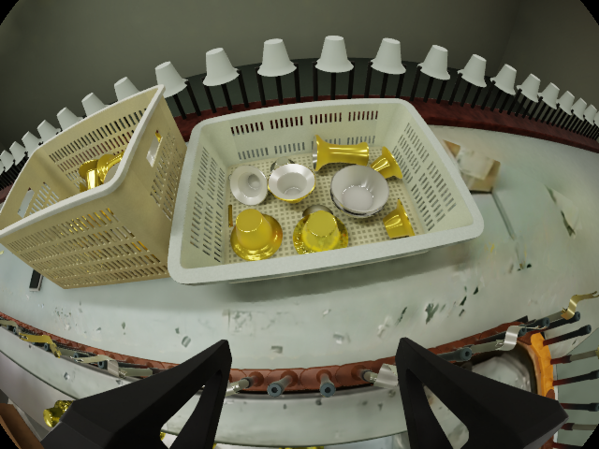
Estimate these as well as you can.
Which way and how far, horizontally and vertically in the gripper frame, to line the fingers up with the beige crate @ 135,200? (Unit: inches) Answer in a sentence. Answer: The gripper should go 9.5 in to the left and 1.5 in up.
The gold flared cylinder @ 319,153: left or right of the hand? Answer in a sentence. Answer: Relative to the gripper, the gold flared cylinder @ 319,153 is on the right.
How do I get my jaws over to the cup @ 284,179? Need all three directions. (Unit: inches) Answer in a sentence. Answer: The gripper-frame move from the fingertips to the cup @ 284,179 is 2.3 in to the left, 1.5 in up and 17.0 in forward.
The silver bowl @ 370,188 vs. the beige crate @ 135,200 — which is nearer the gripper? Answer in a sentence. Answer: Of the silver bowl @ 370,188 and the beige crate @ 135,200, the manipulator's fingertips sit nearer to the beige crate.
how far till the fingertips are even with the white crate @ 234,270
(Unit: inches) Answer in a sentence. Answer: Along the tool axis, the white crate @ 234,270 sits beyond the tool tip by 7.9 in.
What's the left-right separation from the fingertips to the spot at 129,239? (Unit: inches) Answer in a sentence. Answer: Seen from the wrist camera, the spot at 129,239 is offset from the fingertips by 11.4 in to the left.
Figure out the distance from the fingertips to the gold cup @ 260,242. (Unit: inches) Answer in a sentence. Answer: Measured at the fingertips, my distance to the gold cup @ 260,242 is 13.7 in.
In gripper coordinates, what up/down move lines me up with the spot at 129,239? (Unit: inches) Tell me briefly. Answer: It's 1.2 in down in the gripper's frame.
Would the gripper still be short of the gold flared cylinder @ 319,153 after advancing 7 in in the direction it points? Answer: yep
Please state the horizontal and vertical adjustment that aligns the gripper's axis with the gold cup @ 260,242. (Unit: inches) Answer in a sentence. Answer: It's 3.6 in to the left and 2.6 in down in the gripper's frame.
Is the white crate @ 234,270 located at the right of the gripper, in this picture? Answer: nope
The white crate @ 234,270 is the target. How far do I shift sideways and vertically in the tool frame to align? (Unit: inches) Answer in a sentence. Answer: The gripper should go 4.0 in to the left and 2.4 in down.
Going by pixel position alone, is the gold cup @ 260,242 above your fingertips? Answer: Yep.
